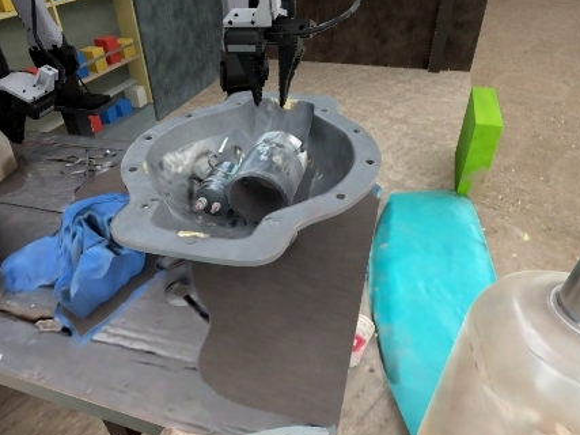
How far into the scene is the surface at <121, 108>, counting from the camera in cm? 217.8
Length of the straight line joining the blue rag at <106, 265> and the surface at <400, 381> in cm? 93.7
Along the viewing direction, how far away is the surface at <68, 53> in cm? 86.0
